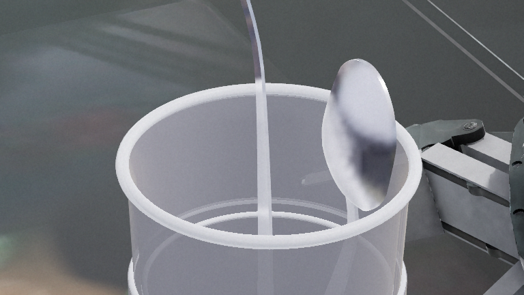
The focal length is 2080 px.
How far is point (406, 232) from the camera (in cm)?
62.7
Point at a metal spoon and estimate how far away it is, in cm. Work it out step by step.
Position in the image: (359, 125)
Edge pixels: (359, 58), (359, 208)
Size in the image = 208 - 58 = 150 px
Real size: about 4.0 cm
Depth = focal length * real size / size in the image = 2080 * 4.0 / 150 = 55.5 cm
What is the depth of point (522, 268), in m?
0.550
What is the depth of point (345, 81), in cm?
51.3
